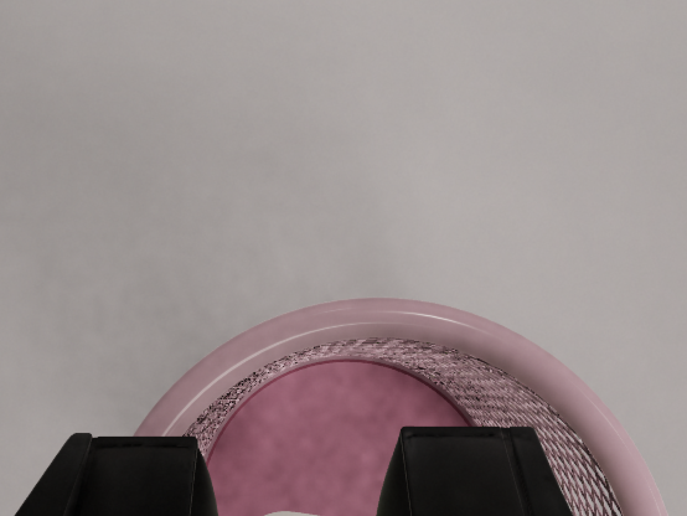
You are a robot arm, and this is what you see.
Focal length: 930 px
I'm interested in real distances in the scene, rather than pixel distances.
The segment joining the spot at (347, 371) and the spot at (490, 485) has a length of 6.0 in.
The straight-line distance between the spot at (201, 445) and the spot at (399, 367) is 2.2 in.
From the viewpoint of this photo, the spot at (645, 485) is 5.5 in away.
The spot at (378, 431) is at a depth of 9.1 in.
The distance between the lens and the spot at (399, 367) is 9.1 in.
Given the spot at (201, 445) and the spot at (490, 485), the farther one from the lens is the spot at (201, 445).
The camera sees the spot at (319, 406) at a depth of 9.1 in.
